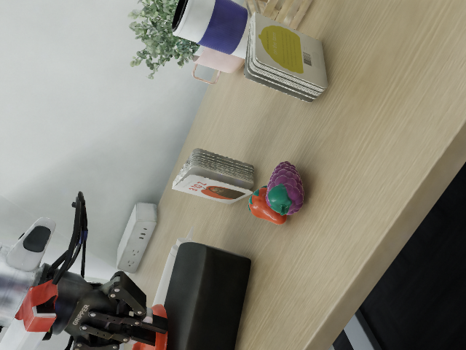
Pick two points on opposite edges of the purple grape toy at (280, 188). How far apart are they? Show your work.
Physical span ≈ 4.0 cm
Edge pixels: (267, 188), (302, 188)
Span in pixels = 302 - 267 = 35 px
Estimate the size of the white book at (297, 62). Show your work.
Physical span ≈ 10.5 cm
Edge pixels: (247, 43), (326, 74)
Span in pixels = √((326 - 247)² + (74 - 43)²) = 85 px
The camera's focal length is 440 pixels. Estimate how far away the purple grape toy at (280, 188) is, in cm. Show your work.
Distance = focal length · physical span / span in pixels = 440 · 4.0 / 35 = 50.3 cm
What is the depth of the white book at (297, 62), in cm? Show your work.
Distance = focal length · physical span / span in pixels = 440 · 10.5 / 85 = 54.4 cm
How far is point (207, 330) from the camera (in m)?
0.561
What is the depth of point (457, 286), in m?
1.197
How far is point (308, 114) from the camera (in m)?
0.570
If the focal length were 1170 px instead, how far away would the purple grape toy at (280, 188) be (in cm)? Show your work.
Distance = focal length · physical span / span in pixels = 1170 · 4.0 / 35 = 133.7 cm
